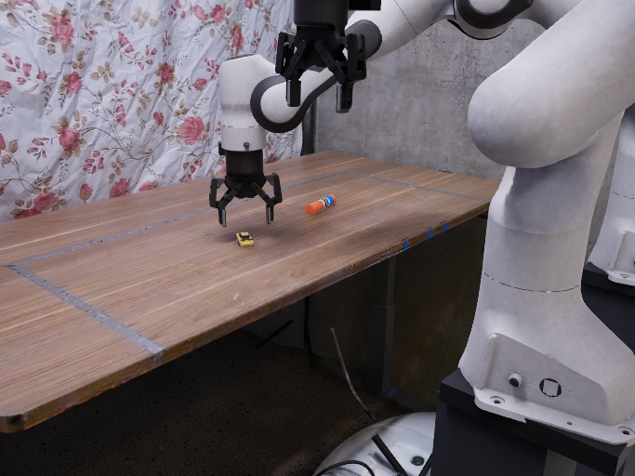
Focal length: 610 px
By my estimate, the spot at x=211, y=364 is 8.0 feet from the camera.
The camera sees the spot at x=241, y=70 at a depth of 3.7 feet.
The camera's distance to the spot at x=321, y=256 comes out to 4.0 feet.
Taking depth into account, the spot at x=241, y=70 and the spot at x=83, y=214 are 1.9 feet apart.
Along the camera's viewing axis, the spot at x=344, y=345 is 7.9 feet out.
The distance between the lens and the spot at x=246, y=329 is 8.9 feet.
